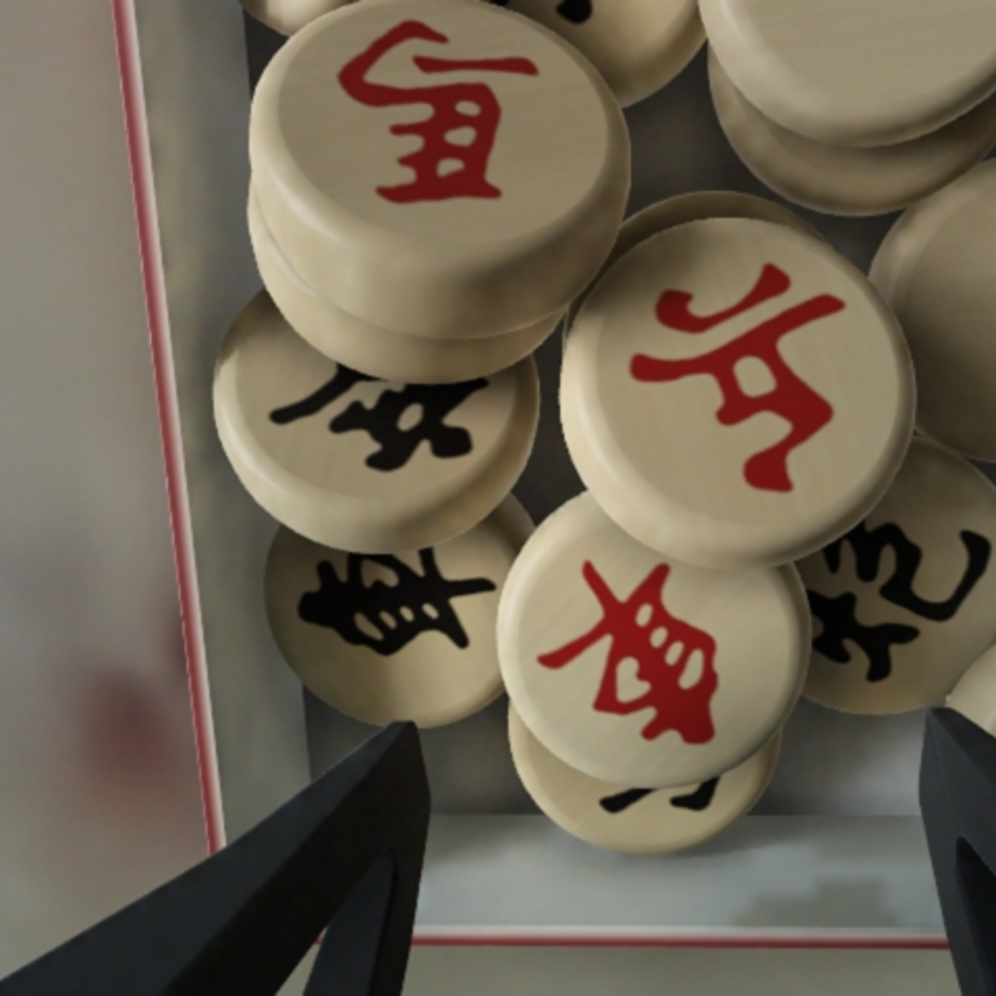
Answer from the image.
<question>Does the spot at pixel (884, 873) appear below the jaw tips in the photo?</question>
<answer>yes</answer>
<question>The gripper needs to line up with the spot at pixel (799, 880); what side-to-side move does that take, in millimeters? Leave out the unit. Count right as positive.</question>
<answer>+22</answer>
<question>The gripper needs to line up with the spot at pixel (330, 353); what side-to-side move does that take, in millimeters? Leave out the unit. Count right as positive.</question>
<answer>-46</answer>
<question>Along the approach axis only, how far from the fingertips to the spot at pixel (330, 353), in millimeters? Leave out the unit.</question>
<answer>32</answer>
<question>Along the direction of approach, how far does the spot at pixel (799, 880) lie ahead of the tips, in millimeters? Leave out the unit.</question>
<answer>20</answer>
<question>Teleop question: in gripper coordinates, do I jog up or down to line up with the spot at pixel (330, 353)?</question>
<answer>up</answer>
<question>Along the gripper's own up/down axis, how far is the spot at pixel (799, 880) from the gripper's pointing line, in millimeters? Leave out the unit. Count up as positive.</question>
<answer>-45</answer>
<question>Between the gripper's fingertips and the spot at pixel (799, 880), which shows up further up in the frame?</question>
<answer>the gripper's fingertips</answer>
